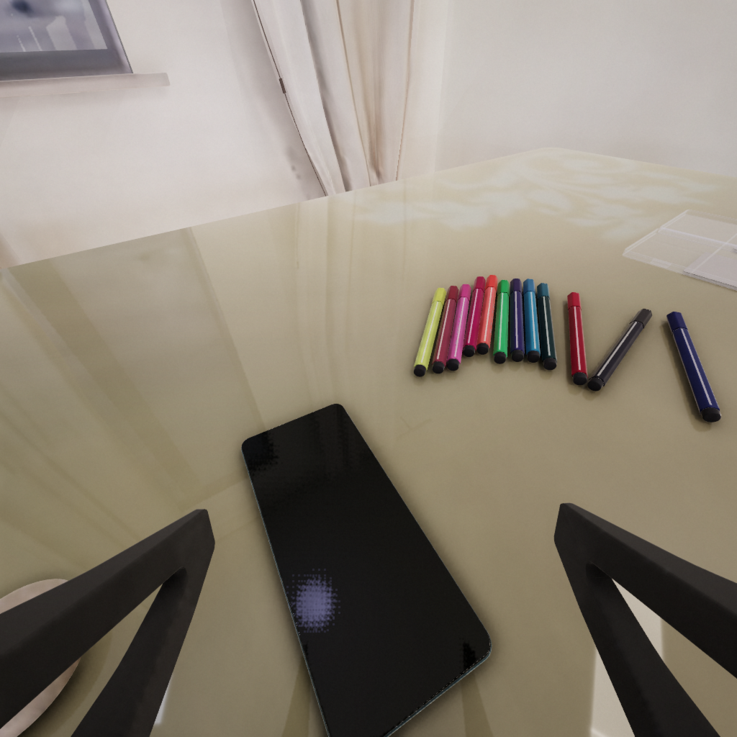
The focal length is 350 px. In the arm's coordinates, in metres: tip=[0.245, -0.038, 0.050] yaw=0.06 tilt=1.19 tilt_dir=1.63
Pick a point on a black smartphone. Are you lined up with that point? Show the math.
Black smartphone: at (375, 571)
Spot straight below the gripper: (383, 607)
Offset right in the picture ≈ -0.003 m
Offset up in the picture ≈ 0.015 m
Picture right, in the arm's axes = (cos(yaw), sin(yaw)) = (cos(0.06), sin(0.06)) = (0.998, 0.060)
Picture up, in the arm's axes = (-sin(yaw), cos(yaw)) = (-0.060, 0.998)
Move = offset right × picture right + offset up × picture up = -0.003 × (0.998, 0.060) + 0.015 × (-0.060, 0.998) = (-0.004, 0.015) m
New position = tip + move = (0.245, -0.038) + (-0.004, 0.015) = (0.241, -0.023) m
Distance to move = √((-0.004)² + 0.015²) = 0.016 m
Lined up (within 0.02 m)? 0.016 < 0.02, so yes
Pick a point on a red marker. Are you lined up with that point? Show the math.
Red marker: at (576, 342)
Spot straight below the gripper: (383, 607)
Offset right in the picture ≈ 0.168 m
Offset up in the picture ≈ 0.187 m
Picture right, in the arm's axes = (cos(yaw), sin(yaw)) = (cos(0.06), sin(0.06)) = (0.998, 0.060)
Picture up, in the arm's axes = (-sin(yaw), cos(yaw)) = (-0.060, 0.998)
Move = offset right × picture right + offset up × picture up = 0.168 × (0.998, 0.060) + 0.187 × (-0.060, 0.998) = (0.156, 0.197) m
New position = tip + move = (0.245, -0.038) + (0.156, 0.197) = (0.401, 0.159) m
Distance to move = √(0.156² + 0.197²) = 0.251 m
Lined up (within 0.02 m)? 0.251 ≥ 0.02, so no
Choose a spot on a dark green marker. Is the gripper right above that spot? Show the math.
Dark green marker: at (549, 358)
Spot straight below the gripper: (383, 607)
Offset right in the picture ≈ 0.138 m
Offset up in the picture ≈ 0.168 m
Picture right, in the arm's axes = (cos(yaw), sin(yaw)) = (cos(0.06), sin(0.06)) = (0.998, 0.060)
Picture up, in the arm's axes = (-sin(yaw), cos(yaw)) = (-0.060, 0.998)
Move = offset right × picture right + offset up × picture up = 0.138 × (0.998, 0.060) + 0.168 × (-0.060, 0.998) = (0.128, 0.176) m
New position = tip + move = (0.245, -0.038) + (0.128, 0.176) = (0.373, 0.138) m
Distance to move = √(0.128² + 0.176²) = 0.218 m
Lined up (within 0.02 m)? 0.218 ≥ 0.02, so no
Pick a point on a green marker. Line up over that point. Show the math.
Green marker: at (500, 319)
Spot straight below the gripper: (383, 607)
Offset right in the picture ≈ 0.115 m
Offset up in the picture ≈ 0.223 m
Picture right, in the arm's axes = (cos(yaw), sin(yaw)) = (cos(0.06), sin(0.06)) = (0.998, 0.060)
Picture up, in the arm's axes = (-sin(yaw), cos(yaw)) = (-0.060, 0.998)
Move = offset right × picture right + offset up × picture up = 0.115 × (0.998, 0.060) + 0.223 × (-0.060, 0.998) = (0.101, 0.229) m
New position = tip + move = (0.245, -0.038) + (0.101, 0.229) = (0.346, 0.191) m
Distance to move = √(0.101² + 0.229²) = 0.250 m
Lined up already (within 0.02 m)? 0.250 ≥ 0.02, so no
